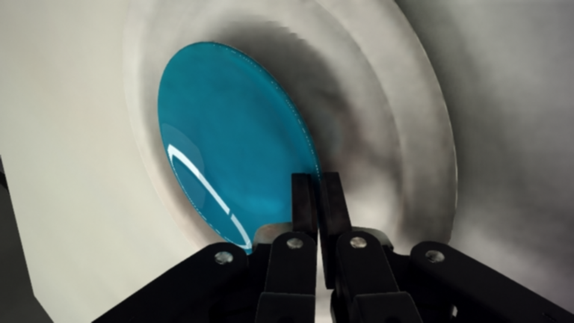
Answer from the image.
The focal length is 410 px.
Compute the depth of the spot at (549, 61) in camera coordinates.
10.8 centimetres

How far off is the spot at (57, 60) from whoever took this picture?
30.2 centimetres

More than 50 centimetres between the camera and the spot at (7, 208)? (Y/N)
Y

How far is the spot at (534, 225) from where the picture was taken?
12.6 centimetres

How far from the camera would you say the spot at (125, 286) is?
39.1 centimetres

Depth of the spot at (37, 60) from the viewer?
32.5 centimetres

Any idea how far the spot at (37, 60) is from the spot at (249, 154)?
24.5 centimetres

